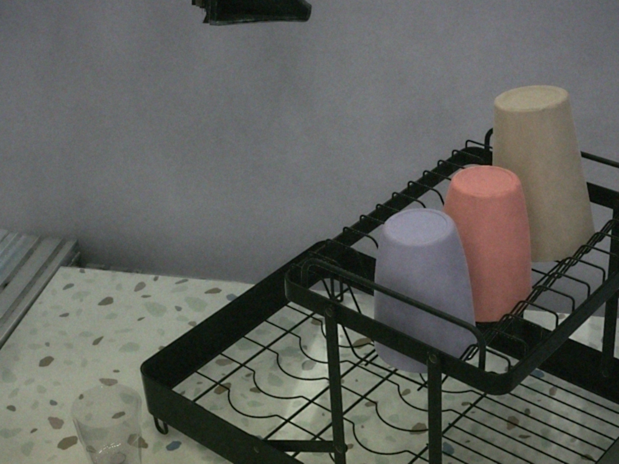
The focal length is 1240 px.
What depth does the camera see the black dish rack at [541, 350] at? (in cm)

87.5

What is the Euclidean distance between the clear cup at [103, 437] and the black dish rack at [541, 350]? (in cm)

41.9

Tell me: point [316, 324] or point [266, 436], which is nearer the camera?

point [266, 436]

Is the clear cup at [103, 437] or is point [68, 157] the farther one from the camera?

point [68, 157]

Say how far point [405, 198] is from point [587, 77]. (in cm)

27.7

Point [405, 198]: more than 50 centimetres from the lens or not? Write 1 for yes and 0 for no.

1

Is point [531, 413] less than 80 centimetres from the camera? Write 1 for yes and 0 for no.

0

Depth of point [417, 113] from the viewer? (in cm)

128.9

